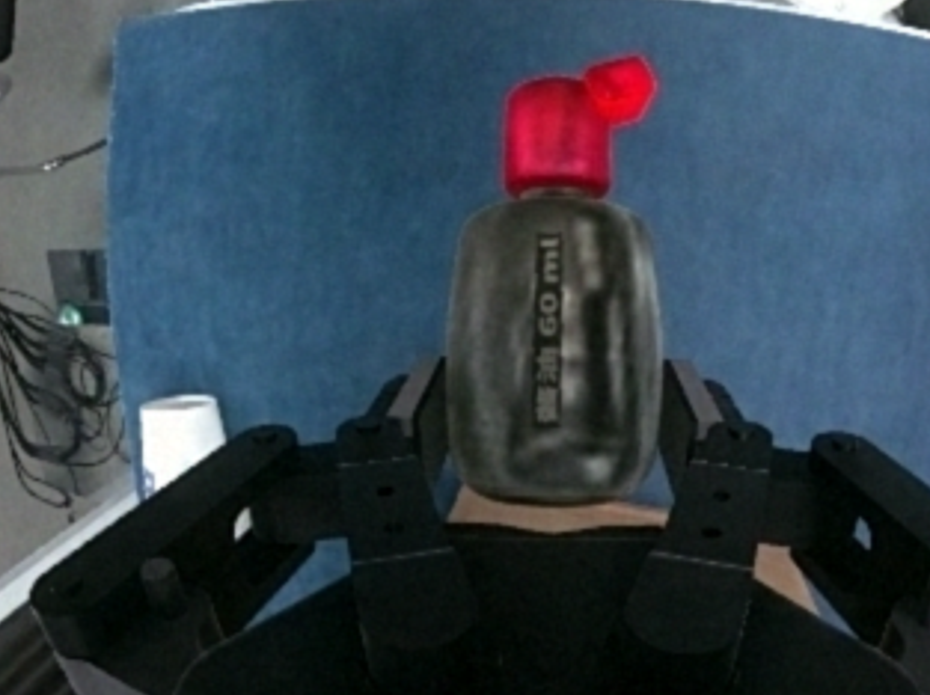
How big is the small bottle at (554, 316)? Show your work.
Actual size ≈ 10.0 cm
Edge pixels: (554, 77), (554, 507)
Size in pixels = 507 − 77 = 430 px
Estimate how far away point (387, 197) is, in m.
0.37
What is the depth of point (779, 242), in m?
0.36
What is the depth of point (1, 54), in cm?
62.6
